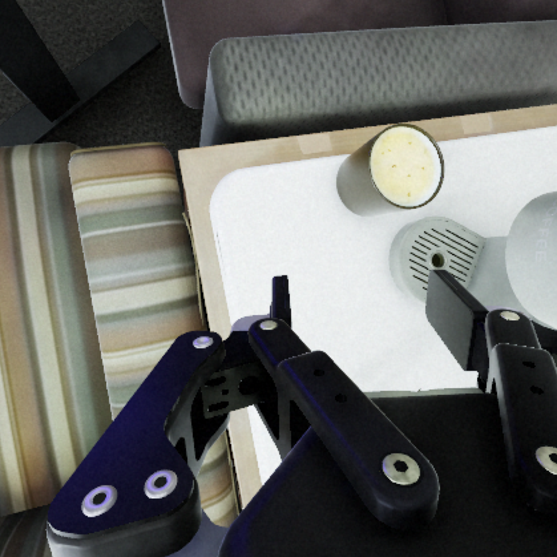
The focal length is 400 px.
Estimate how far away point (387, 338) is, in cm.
50.1
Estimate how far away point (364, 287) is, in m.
0.498
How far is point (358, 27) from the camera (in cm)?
78.6
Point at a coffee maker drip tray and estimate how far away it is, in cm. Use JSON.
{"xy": [392, 262], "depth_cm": 49.2}
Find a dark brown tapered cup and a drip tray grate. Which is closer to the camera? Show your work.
Dark brown tapered cup: at (374, 176), depth: about 40.7 cm
Drip tray grate: at (439, 261), depth: about 50.5 cm
Compare the depths: 40.7 < 50.5
Closer to the camera: dark brown tapered cup
